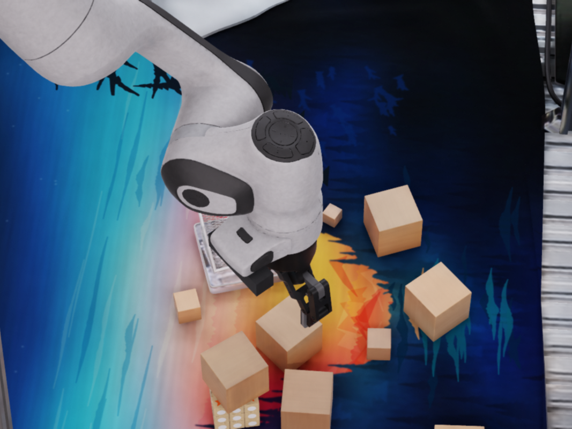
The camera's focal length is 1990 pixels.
The tiny wooden block at (331, 219) is farther from the camera than point (305, 180) by 44 centimeters.
Between point (305, 180) and point (480, 372), the distance is 46 centimeters.
The large wooden block at (445, 294) appears at a camera distance of 249 centimeters.
The direct distance between the large wooden block at (445, 294) and point (513, 140) works out to 31 centimeters.
Seen from the camera, point (526, 416) lies at a depth of 246 centimeters.
The distance from the camera to point (415, 389) is 249 centimeters.
Going straight from the tiny wooden block at (331, 219) to point (526, 416) covers 37 centimeters.
From the lens, point (480, 372) is about 250 centimeters away.
